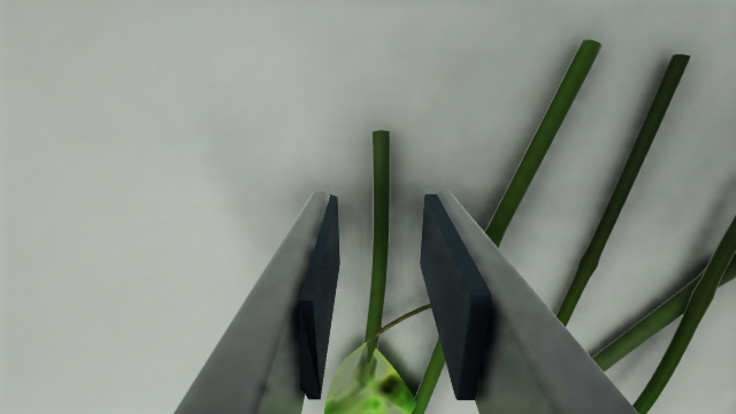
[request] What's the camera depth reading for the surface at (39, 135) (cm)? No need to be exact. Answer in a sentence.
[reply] I'd estimate 10 cm.
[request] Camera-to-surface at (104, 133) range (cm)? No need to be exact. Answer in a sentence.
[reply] That's 10 cm.
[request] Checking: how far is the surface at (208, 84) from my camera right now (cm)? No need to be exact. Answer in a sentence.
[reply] I'd estimate 9 cm.
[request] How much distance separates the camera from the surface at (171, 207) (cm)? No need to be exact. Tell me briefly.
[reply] Depth: 11 cm.
